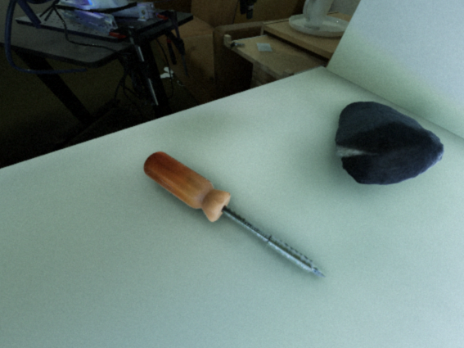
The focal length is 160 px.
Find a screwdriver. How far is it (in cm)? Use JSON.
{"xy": [190, 185], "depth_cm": 14.0}
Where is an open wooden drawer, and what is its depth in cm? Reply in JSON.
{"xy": [292, 61], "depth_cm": 57.0}
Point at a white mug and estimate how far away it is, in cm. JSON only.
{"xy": [319, 7], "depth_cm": 60.9}
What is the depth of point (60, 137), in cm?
113.2
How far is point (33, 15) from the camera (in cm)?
53.2
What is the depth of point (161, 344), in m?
0.104
